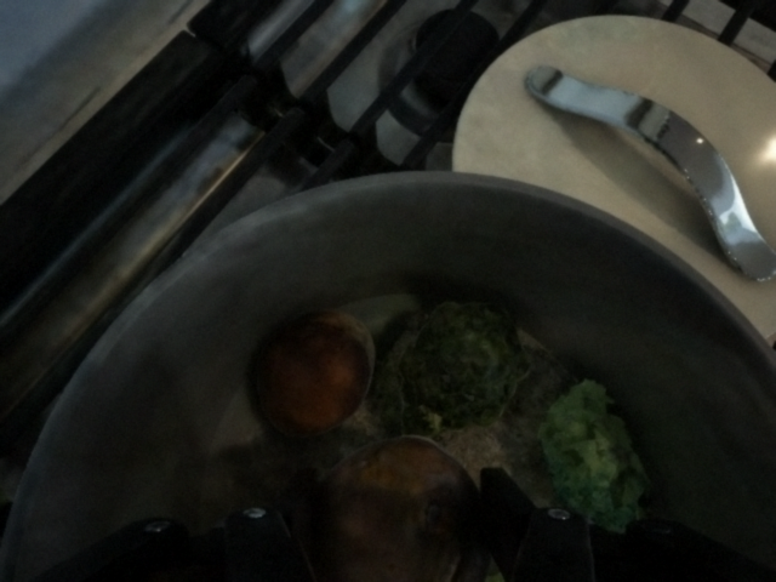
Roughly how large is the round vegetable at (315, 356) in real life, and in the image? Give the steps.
Actual size: about 5.0 cm
Endpoints: (315, 310), (315, 435)
Size in the image = 435 - 310 = 125 px
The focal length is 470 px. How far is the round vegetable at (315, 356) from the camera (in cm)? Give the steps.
Depth = focal length * actual size / size in the image = 470 * 5.0 / 125 = 18.8 cm
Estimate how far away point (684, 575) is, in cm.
8.6
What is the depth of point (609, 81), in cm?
25.8
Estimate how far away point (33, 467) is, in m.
0.11
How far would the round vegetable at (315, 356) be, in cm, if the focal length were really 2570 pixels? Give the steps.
Depth = focal length * actual size / size in the image = 2570 * 5.0 / 125 = 102.8 cm
